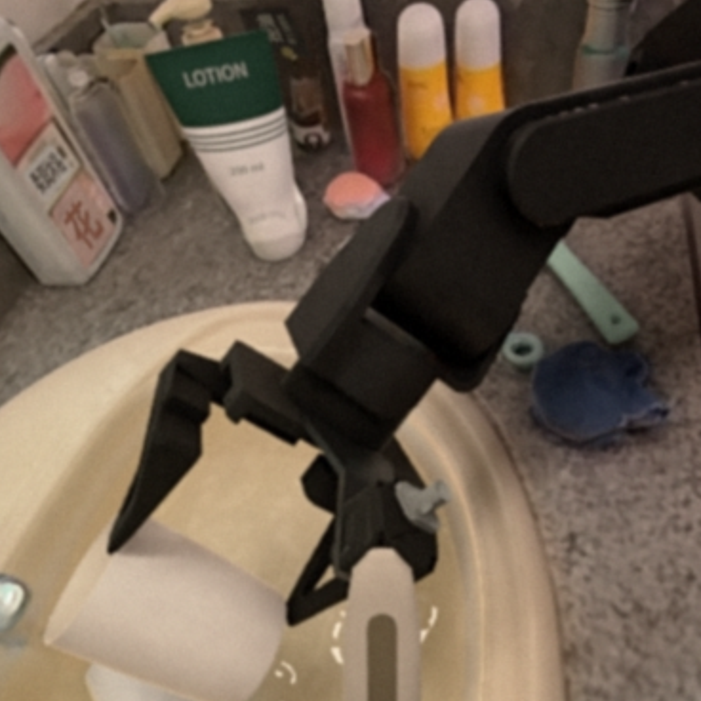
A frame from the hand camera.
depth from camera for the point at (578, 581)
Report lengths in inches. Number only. 14.5
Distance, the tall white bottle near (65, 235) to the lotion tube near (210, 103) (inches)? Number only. 7.7
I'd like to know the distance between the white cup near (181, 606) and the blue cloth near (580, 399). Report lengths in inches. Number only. 10.3
